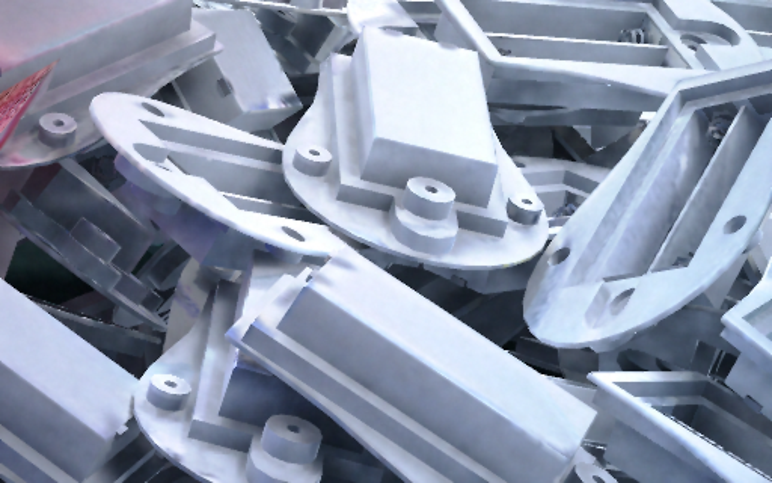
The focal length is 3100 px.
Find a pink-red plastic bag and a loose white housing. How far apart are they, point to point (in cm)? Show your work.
Pink-red plastic bag: pixel (21, 98), depth ≈ 59.8 cm
Loose white housing: pixel (398, 160), depth ≈ 60.8 cm
Gap in the image plane ≈ 7.4 cm
Depth gap = 60.8 - 59.8 = 1.0 cm
Total distance = sqrt(gap in the image plane^2 + depth gap^2) = sqrt(7.4^2 + 1.0^2) = 7.5 cm
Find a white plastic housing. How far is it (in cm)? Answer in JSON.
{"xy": [671, 177], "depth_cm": 62.9}
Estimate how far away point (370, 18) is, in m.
0.686
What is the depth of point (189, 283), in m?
0.630
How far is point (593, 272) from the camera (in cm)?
61.0
